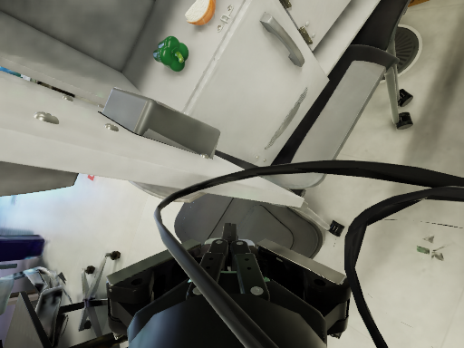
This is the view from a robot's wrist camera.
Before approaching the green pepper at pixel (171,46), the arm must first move 9 centimetres left and 22 centimetres up.
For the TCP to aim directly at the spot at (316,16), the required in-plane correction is 15 centimetres right and 29 centimetres up.
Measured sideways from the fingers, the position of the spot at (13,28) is 31 centimetres left.
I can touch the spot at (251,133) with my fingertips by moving 4 centimetres right, 9 centimetres up and 30 centimetres forward.
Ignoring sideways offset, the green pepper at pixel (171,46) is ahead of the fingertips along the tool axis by 19 centimetres.
